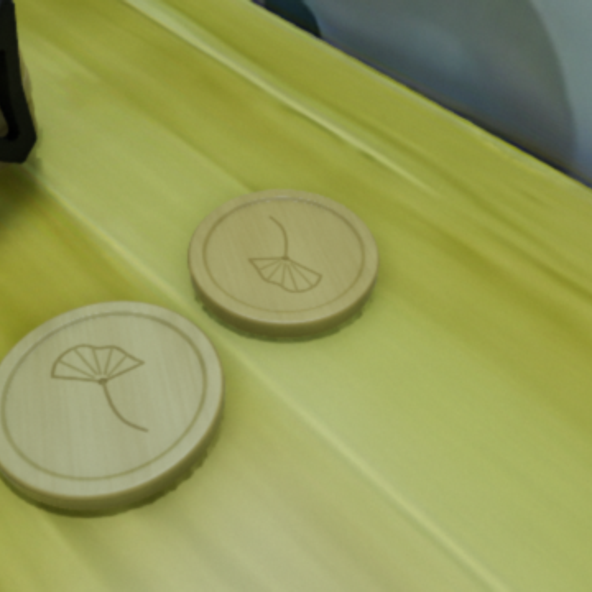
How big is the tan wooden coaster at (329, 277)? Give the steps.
True size: about 7.6 cm
Edges: (187, 263), (379, 263)
Size in pixels = 379 - 187 = 192 px
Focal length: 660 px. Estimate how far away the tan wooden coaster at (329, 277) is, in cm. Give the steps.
Distance from the camera = focal length * true size / size in pixels = 660 * 7.6 / 192 = 26.1 cm
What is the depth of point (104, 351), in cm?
22.7
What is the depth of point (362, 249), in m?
0.269
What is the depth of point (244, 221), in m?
0.275
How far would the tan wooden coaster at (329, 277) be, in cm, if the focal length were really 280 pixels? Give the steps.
Distance from the camera = focal length * true size / size in pixels = 280 * 7.6 / 192 = 11.1 cm
